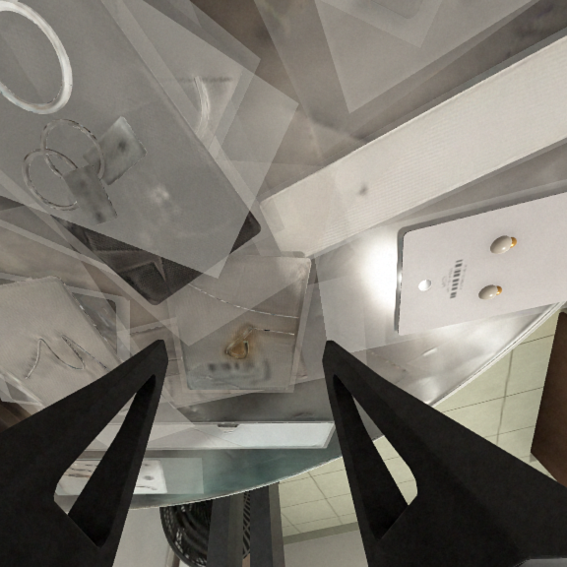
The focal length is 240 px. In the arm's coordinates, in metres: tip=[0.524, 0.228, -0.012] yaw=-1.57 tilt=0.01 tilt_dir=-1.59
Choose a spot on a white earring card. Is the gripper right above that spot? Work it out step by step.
White earring card: at (509, 270)
Spot straight below the gripper: (246, 344)
Gap right in the image ~ 0.116 m
Gap up in the image ~ 0.039 m
Image right, in the arm's axes = (cos(yaw), sin(yaw)) = (cos(-1.57), sin(-1.57)) = (0.001, -1.000)
Image up, in the arm's axes = (-sin(yaw), cos(yaw)) = (1.000, 0.001)
Move = gap right * image right + gap up * image up = 0.116 * (0.001, -1.000) + 0.039 * (1.000, 0.001) = (0.039, -0.116) m
New position = tip + move = (0.524, 0.228) + (0.039, -0.116) = (0.563, 0.112) m
Length of the move = sqrt(0.039**2 + (-0.116)**2) = 0.122 m
Lined up (within 0.02 m)? 0.122 >= 0.02, so no
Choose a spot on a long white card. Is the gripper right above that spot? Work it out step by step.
Long white card: at (489, 138)
Spot straight below the gripper: (246, 344)
Gap right in the image ~ 0.081 m
Gap up in the image ~ 0.087 m
Image right, in the arm's axes = (cos(yaw), sin(yaw)) = (cos(-1.57), sin(-1.57)) = (0.001, -1.000)
Image up, in the arm's axes = (-sin(yaw), cos(yaw)) = (1.000, 0.001)
Move = gap right * image right + gap up * image up = 0.081 * (0.001, -1.000) + 0.087 * (1.000, 0.001) = (0.087, -0.081) m
New position = tip + move = (0.524, 0.228) + (0.087, -0.081) = (0.611, 0.147) m
Length of the move = sqrt(0.087**2 + (-0.081)**2) = 0.119 m
Lined up (within 0.02 m)? 0.119 >= 0.02, so no
